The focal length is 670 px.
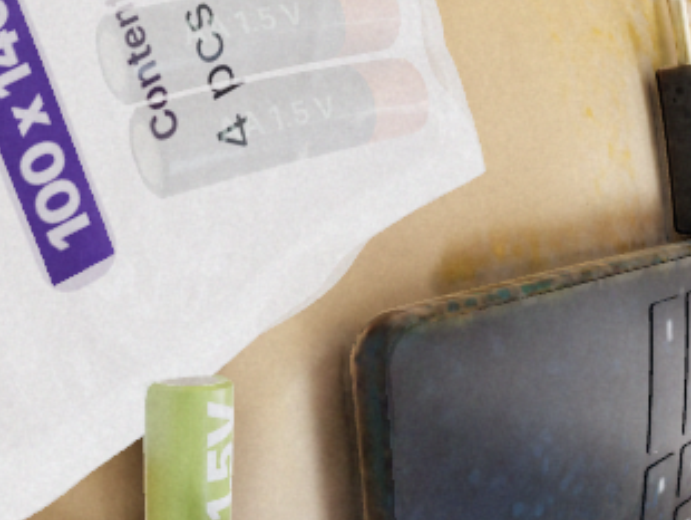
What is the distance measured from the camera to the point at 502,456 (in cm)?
13.1

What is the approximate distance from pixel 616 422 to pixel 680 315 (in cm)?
3.7

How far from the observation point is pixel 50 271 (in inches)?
3.22

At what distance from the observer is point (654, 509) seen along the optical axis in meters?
0.168

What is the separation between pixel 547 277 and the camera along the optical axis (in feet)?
0.458

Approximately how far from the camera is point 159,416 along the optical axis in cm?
9.5

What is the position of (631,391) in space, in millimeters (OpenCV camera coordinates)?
(73, 29, 157)

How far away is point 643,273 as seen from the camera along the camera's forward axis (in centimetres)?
15.8

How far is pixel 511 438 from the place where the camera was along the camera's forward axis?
0.132 m

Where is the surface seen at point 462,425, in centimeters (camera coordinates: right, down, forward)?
(2.3, 3.0, 12.4)

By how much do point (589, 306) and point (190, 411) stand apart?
0.093 meters

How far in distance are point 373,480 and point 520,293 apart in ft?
0.154

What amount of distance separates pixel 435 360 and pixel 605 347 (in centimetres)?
5.3

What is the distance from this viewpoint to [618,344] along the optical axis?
0.152 m
